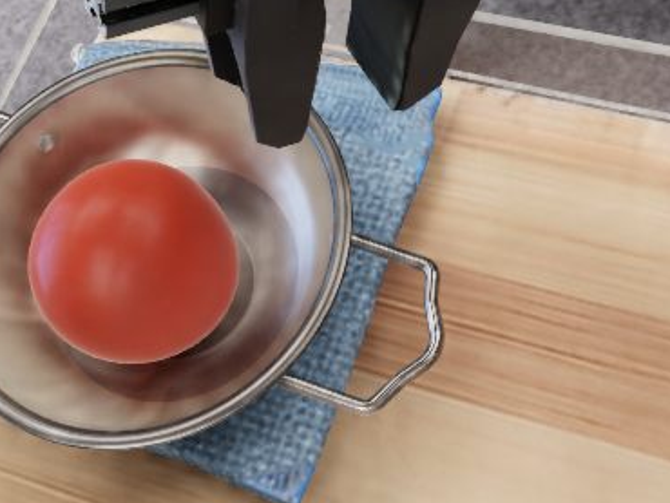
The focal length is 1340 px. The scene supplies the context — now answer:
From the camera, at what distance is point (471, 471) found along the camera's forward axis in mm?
293

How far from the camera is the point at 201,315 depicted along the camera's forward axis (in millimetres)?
289

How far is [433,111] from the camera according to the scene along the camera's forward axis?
12.96 inches

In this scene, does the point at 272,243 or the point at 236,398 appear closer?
the point at 236,398

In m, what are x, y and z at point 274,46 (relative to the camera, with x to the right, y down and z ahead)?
(-0.011, -0.038, 0.247)

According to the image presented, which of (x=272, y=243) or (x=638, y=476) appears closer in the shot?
(x=638, y=476)

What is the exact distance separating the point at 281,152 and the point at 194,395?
0.197ft

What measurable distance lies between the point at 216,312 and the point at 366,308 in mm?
37

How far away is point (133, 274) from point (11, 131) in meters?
0.060

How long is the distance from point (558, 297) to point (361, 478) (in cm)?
6.1

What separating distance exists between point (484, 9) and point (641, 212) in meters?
0.783

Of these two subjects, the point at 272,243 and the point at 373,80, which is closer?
the point at 373,80

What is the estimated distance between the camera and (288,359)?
0.900 feet

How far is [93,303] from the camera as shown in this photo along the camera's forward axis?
0.281m

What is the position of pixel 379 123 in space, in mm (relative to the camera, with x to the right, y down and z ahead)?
(11, -31, 329)

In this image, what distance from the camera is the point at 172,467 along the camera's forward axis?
0.310 meters

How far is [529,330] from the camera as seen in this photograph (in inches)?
11.96

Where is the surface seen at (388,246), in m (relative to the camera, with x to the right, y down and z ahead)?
(0.011, -0.001, 0.282)

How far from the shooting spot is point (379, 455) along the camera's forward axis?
0.300 meters

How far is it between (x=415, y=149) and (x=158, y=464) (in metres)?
0.096

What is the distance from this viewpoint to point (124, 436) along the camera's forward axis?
0.904 ft
